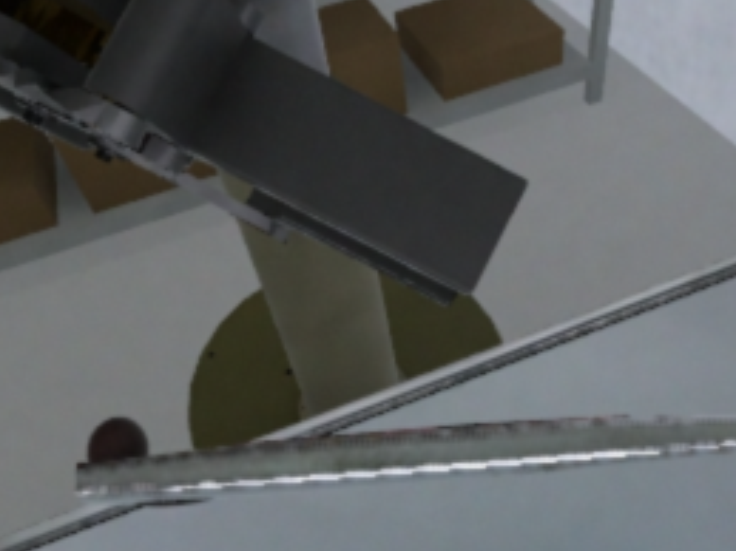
What is the distance between the camera and the point at (421, 248) in centimeters? It's 12.3 centimeters away.
I'd like the distance from the camera to the point at (336, 197). Give it in centimeters. About 12.3 centimeters.
From this vantage point, how far off is the point at (115, 112) in centimeters? Approximately 10.2 centimeters.
Report the depth value at the point at (686, 435). Give it in centimeters. The point at (686, 435) sits about 15.0 centimeters away.
Depth reading at the point at (444, 464) in centimeters? Maybe 15.1 centimeters.
What's the straight distance from the point at (336, 197) over to the point at (686, 435) in centimeters? I'd say 9.2 centimeters.
If I'm looking through this camera, how far away is the point at (217, 345) in centimeters? Close to 132.3 centimeters.
Distance from the point at (115, 112) to the point at (228, 413) in centimeters? Looks like 116.2 centimeters.
